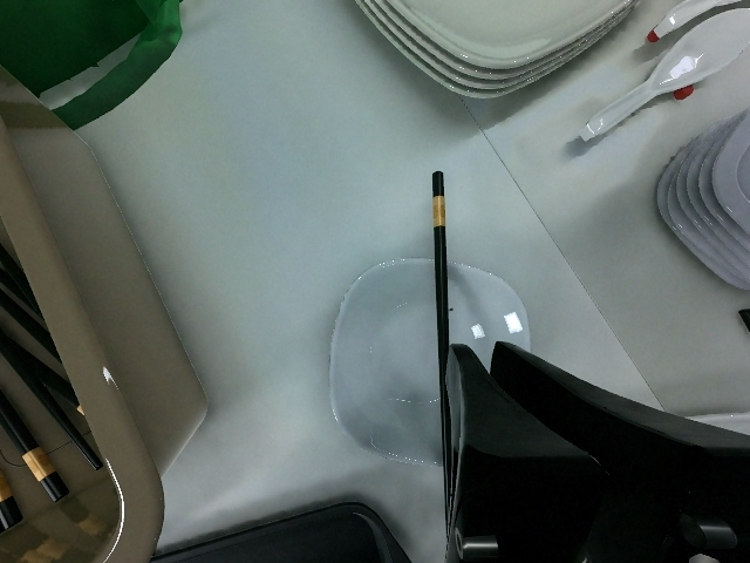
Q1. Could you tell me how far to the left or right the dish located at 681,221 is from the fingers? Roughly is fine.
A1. Right 18 centimetres

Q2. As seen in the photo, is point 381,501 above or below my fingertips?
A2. Below

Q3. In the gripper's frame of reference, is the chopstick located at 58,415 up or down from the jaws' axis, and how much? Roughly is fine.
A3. Down 7 centimetres

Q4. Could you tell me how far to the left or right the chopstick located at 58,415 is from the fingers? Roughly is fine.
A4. Left 25 centimetres

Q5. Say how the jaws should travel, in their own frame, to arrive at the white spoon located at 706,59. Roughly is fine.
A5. Right 22 centimetres, up 18 centimetres, forward 15 centimetres

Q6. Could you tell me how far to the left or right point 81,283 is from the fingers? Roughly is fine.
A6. Left 19 centimetres

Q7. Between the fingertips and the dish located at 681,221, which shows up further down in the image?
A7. The fingertips

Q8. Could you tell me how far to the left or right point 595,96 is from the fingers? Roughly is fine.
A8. Right 14 centimetres

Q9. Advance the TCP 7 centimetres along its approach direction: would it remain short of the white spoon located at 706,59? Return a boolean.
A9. True

